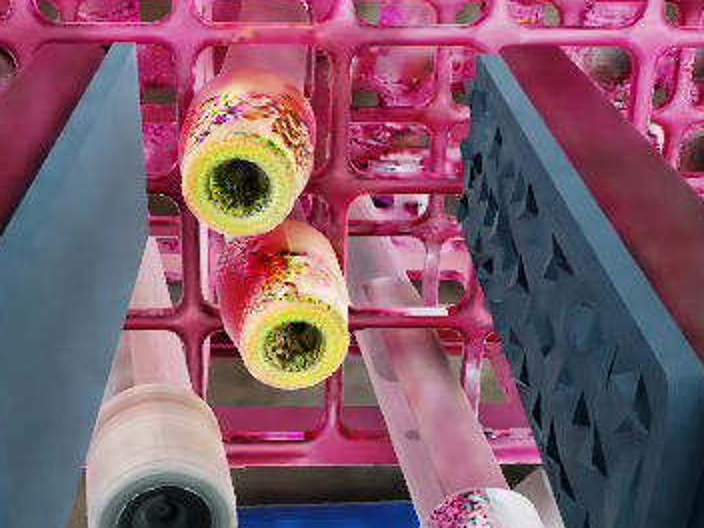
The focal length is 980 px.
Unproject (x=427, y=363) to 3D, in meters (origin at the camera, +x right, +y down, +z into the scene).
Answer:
(0.011, 0.014, 0.142)

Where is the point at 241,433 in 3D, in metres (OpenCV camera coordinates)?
(-0.016, 0.025, 0.144)

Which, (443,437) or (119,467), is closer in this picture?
(119,467)

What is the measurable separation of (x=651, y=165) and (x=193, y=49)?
0.071m

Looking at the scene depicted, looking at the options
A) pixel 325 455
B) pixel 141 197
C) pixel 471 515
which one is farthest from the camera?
pixel 325 455

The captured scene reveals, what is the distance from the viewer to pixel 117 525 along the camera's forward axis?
0.329 feet

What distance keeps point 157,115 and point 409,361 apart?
0.057 m

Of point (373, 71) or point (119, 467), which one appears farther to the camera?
point (373, 71)

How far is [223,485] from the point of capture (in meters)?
0.101

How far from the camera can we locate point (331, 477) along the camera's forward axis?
230 mm

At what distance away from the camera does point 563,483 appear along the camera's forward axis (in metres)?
0.060

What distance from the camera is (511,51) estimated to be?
0.089 metres

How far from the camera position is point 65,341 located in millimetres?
61

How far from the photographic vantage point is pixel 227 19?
0.184 meters

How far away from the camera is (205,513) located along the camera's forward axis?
0.337 feet

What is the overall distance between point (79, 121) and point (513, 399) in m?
0.107

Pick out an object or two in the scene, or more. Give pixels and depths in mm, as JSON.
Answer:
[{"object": "capped tube", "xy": [139, 507], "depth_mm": 101}]

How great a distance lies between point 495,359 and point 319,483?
7.5 cm
